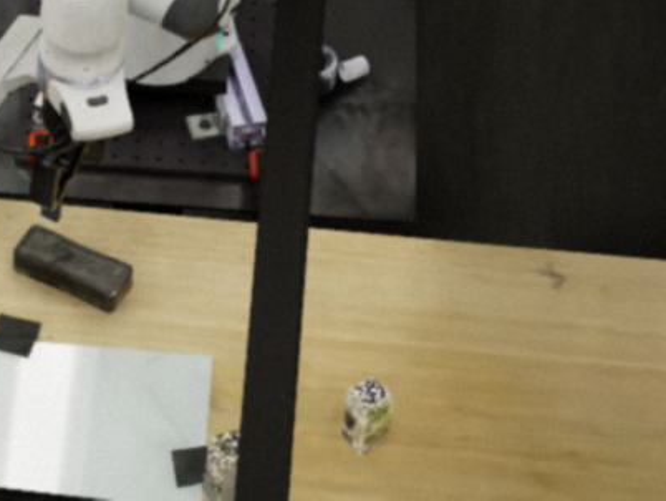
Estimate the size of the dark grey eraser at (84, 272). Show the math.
Real span: about 13.1 cm
Endpoints: (18, 243), (127, 292)
Span in the image = sqrt((127 - 18)^2 + (292 - 243)^2) = 120 px
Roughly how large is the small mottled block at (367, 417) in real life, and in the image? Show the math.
Real span: about 8.7 cm
Endpoints: (362, 454), (373, 376)
Span in the image = sqrt((373 - 362)^2 + (454 - 376)^2) = 79 px
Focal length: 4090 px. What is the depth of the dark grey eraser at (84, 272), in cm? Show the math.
Distance = focal length * real span / span in the image = 4090 * 13.1 / 120 = 446.5 cm
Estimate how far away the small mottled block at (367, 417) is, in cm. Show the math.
Distance = focal length * real span / span in the image = 4090 * 8.7 / 79 = 450.4 cm
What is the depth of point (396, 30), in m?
4.799
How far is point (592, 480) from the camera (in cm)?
432.1
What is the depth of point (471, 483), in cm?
431.1
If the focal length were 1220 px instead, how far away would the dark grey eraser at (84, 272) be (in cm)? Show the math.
Distance = focal length * real span / span in the image = 1220 * 13.1 / 120 = 133.2 cm
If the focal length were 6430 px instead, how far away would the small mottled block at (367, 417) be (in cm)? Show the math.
Distance = focal length * real span / span in the image = 6430 * 8.7 / 79 = 708.1 cm
